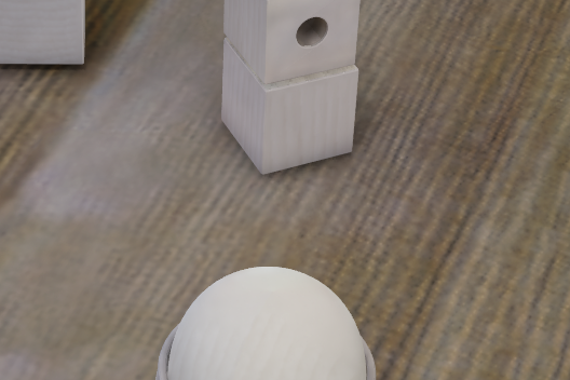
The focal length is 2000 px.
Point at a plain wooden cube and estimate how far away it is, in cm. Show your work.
Pixel: (290, 122)
Edges: (222, 103), (355, 114)
Apparent size = √((355 − 222)² + (114 − 103)²) = 133 px
Actual size ≈ 4.1 cm
Depth = focal length × actual size ÷ apparent size = 2000 × 4.1 ÷ 133 = 61.7 cm
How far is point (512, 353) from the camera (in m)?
0.525
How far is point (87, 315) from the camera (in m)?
0.531
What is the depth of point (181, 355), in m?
0.424
